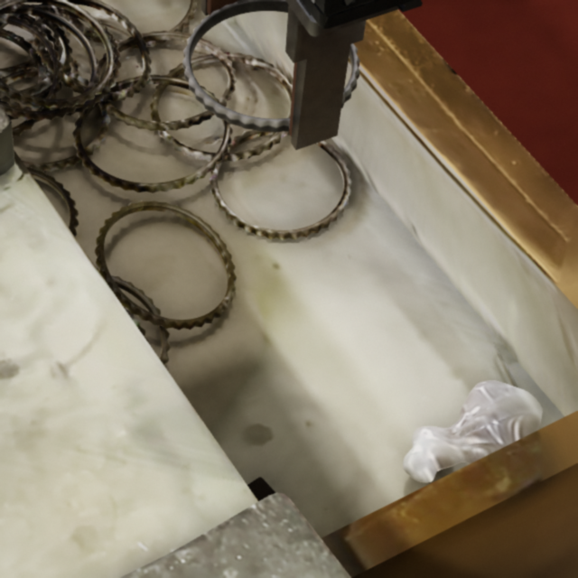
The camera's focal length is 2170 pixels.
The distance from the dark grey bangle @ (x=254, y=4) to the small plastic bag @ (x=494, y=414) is 8.3 in.
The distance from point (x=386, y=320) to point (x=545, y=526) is 5.9 in.
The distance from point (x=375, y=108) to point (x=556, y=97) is 15.1 in.
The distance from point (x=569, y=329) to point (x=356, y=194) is 6.3 in.
